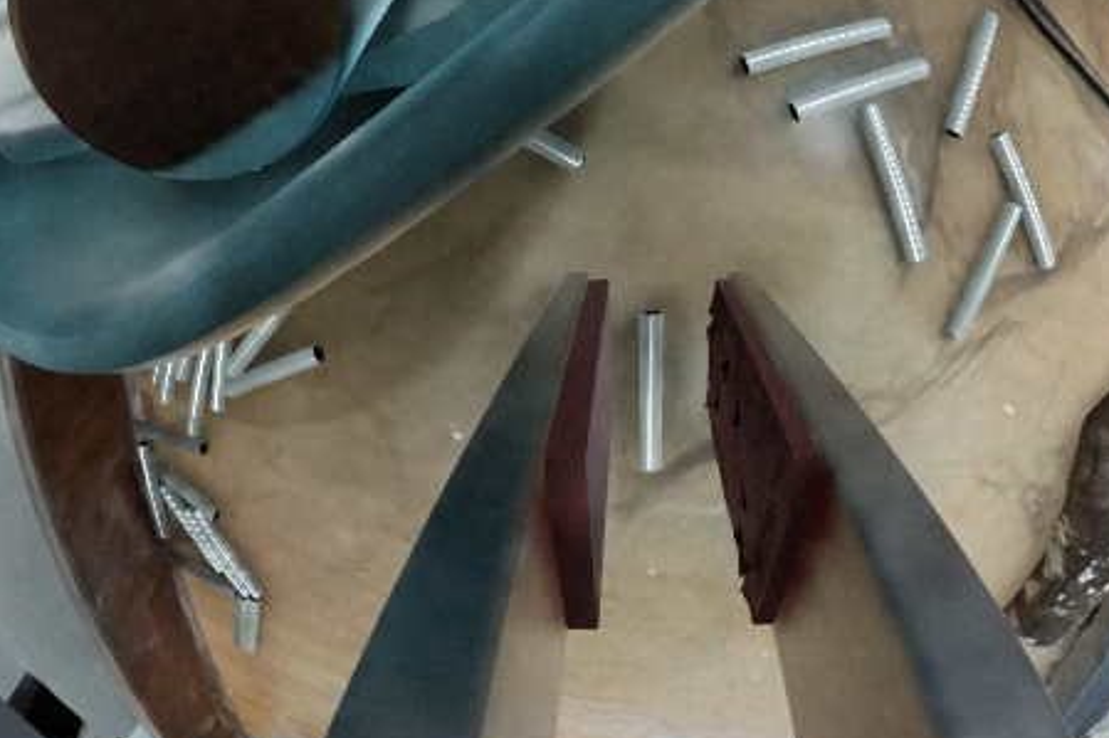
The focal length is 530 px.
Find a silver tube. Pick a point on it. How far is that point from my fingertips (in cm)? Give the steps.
Where the fingertips would meet: at (658, 345), depth ≈ 7.9 cm
Silver tube: at (648, 378), depth ≈ 9.6 cm
Forward = object depth - fingertip depth = 9.6 - 7.9 = 1.7 cm
Right of the fingertips ≈ -0.1 cm
Down from the fingertips ≈ 0.5 cm
Total distance = √(forward² + right² + down²) = √(1.7² + (-0.1)² + 0.5²) = 1.8 cm
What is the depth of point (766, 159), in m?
0.088
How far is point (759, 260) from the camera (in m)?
0.094
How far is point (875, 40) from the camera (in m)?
0.079
